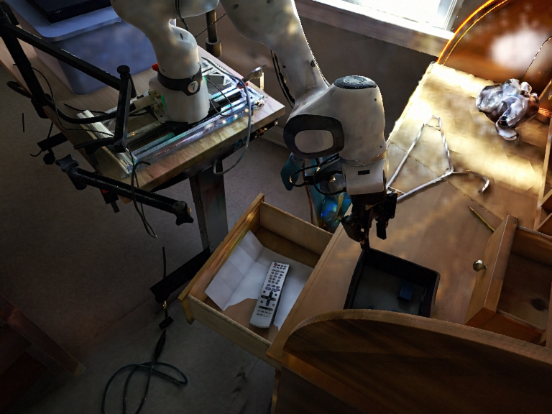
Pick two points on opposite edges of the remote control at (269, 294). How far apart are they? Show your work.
True span ~ 5.2 cm
Edge pixels: (260, 291), (280, 299)
Span in the image = sqrt((280 - 260)**2 + (299 - 291)**2) = 22 px
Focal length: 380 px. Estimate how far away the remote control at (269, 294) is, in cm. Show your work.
Distance = focal length * true span / span in the image = 380 * 5.2 / 22 = 89.8 cm
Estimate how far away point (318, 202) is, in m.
1.218
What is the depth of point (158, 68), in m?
1.053
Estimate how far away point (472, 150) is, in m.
1.140
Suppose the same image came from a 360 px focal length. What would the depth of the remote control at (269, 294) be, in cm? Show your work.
Distance = focal length * true span / span in the image = 360 * 5.2 / 22 = 85.1 cm
